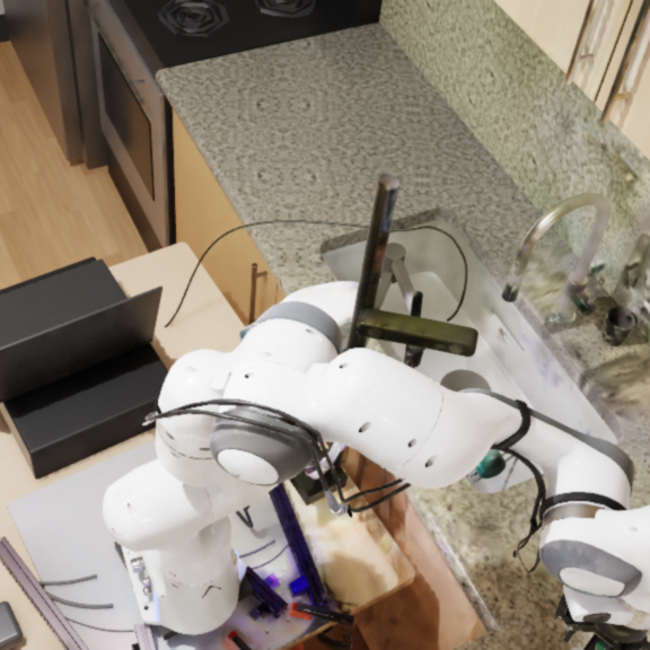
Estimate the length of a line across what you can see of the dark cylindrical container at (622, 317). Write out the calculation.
True size ≈ 7.7 cm
Opposite edges: (605, 343), (628, 309)
Size in the image = √((628 - 605)² + (343 - 309)²) = 41 px
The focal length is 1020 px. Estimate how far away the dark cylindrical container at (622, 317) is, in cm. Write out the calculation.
Distance from the camera = focal length × true size / size in the image = 1020 × 7.7 / 41 = 191.6 cm
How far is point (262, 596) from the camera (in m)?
1.675
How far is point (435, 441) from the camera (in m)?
1.052
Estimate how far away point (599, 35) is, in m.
1.432
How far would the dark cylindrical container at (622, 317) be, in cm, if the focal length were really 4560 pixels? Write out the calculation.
Distance from the camera = focal length × true size / size in the image = 4560 × 7.7 / 41 = 856.4 cm
